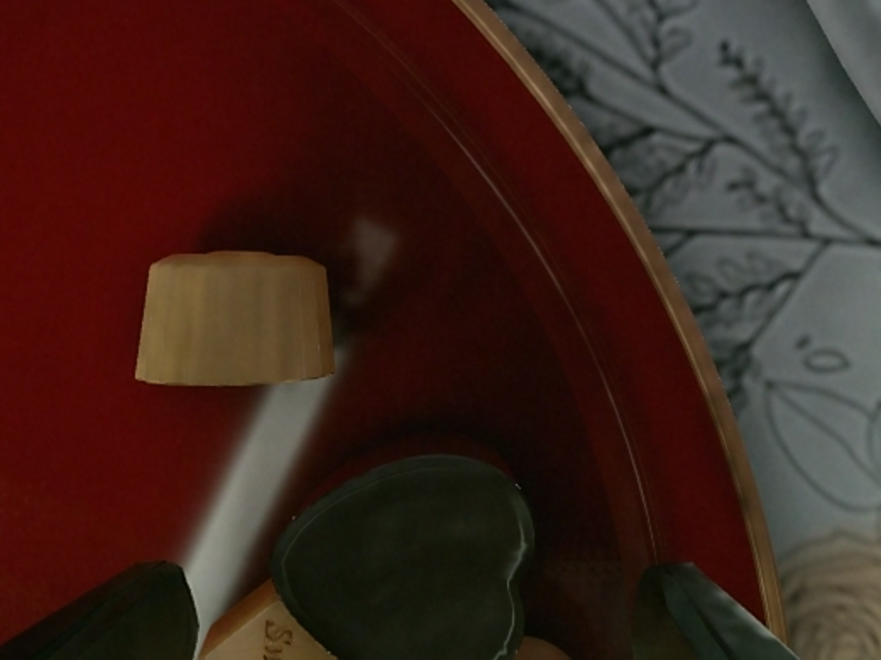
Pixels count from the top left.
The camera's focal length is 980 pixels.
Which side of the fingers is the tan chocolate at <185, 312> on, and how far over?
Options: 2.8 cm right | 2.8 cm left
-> 2.8 cm left
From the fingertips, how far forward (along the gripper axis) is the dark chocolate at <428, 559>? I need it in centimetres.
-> 1.1 cm
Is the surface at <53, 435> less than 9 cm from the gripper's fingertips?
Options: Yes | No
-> Yes
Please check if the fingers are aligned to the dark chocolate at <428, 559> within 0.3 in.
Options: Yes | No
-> No
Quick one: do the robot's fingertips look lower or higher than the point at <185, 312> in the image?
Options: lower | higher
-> lower
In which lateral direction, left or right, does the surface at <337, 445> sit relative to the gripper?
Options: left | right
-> left
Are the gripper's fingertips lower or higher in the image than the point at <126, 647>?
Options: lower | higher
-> higher
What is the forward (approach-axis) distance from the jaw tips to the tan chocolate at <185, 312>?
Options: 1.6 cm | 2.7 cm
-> 2.7 cm
